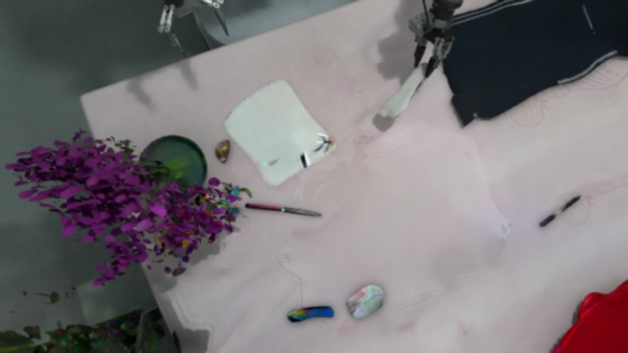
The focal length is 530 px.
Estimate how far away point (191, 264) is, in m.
1.369
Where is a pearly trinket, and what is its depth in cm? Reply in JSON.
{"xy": [357, 305], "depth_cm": 134.3}
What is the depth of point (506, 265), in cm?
138.7
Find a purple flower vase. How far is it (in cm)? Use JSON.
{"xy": [178, 171], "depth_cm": 131.7}
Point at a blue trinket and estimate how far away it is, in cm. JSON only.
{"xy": [296, 314], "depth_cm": 133.5}
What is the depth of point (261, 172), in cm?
139.9
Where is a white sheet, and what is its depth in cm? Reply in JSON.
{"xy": [268, 139], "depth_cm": 140.8}
